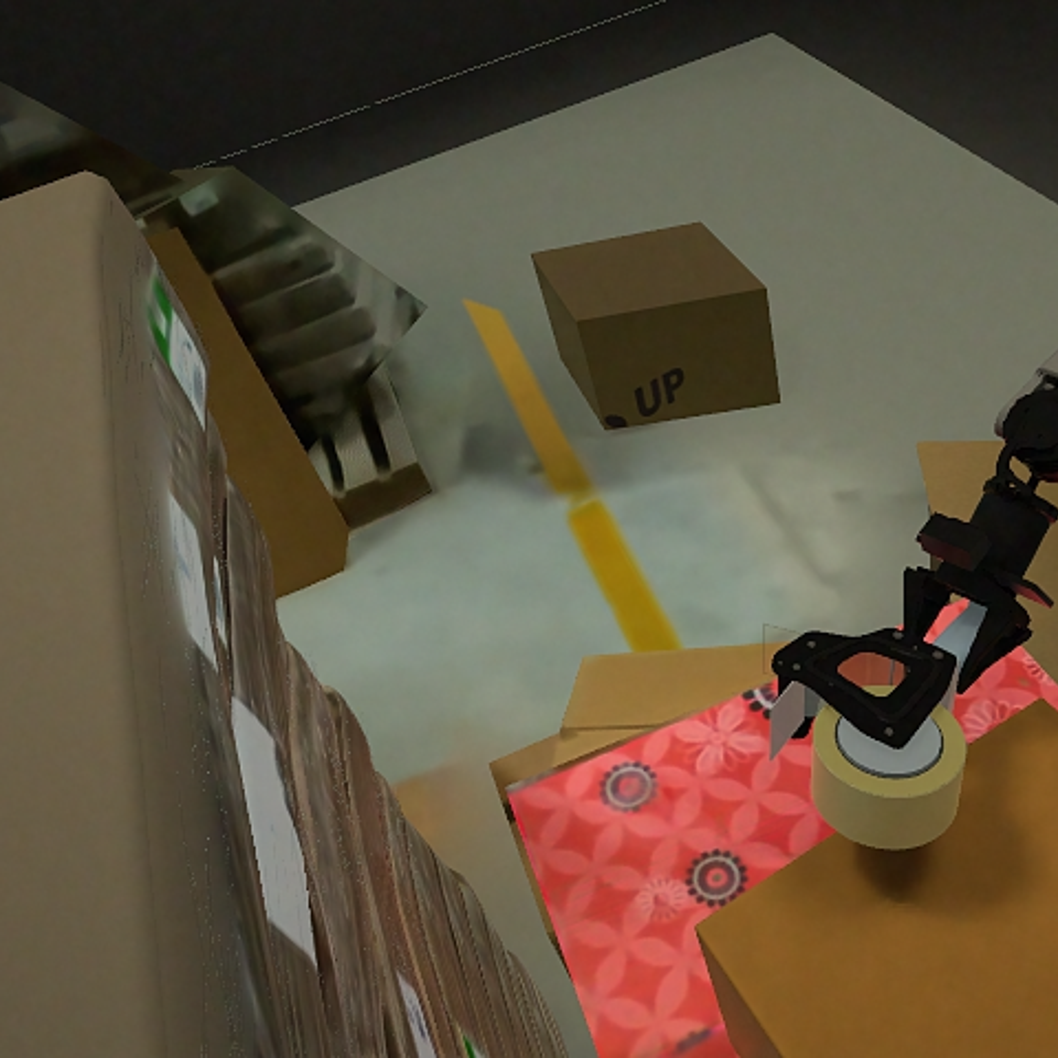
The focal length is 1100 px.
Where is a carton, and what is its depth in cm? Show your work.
Location: (644, 340)
Endpoints: (642, 231), (673, 420)
Span in the image = sqrt((673 - 642)^2 + (420 - 231)^2) = 192 px
True span ≈ 51.4 cm
Depth = focal length * true span / span in the image = 1100 * 51.4 / 192 = 294.5 cm
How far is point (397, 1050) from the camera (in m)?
0.75
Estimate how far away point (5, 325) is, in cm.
56.4
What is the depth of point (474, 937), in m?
1.32
